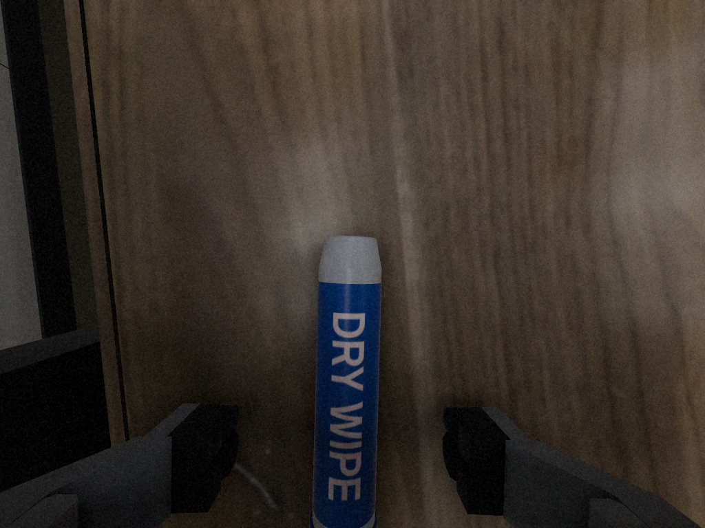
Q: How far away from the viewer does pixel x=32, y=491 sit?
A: around 4.6cm
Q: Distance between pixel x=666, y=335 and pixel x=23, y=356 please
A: around 53.2cm
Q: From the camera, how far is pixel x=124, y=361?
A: around 9.2cm
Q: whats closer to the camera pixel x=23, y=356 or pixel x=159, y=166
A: pixel x=159, y=166
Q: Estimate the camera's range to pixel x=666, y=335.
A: around 9.3cm
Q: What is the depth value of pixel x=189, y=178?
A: around 9.1cm
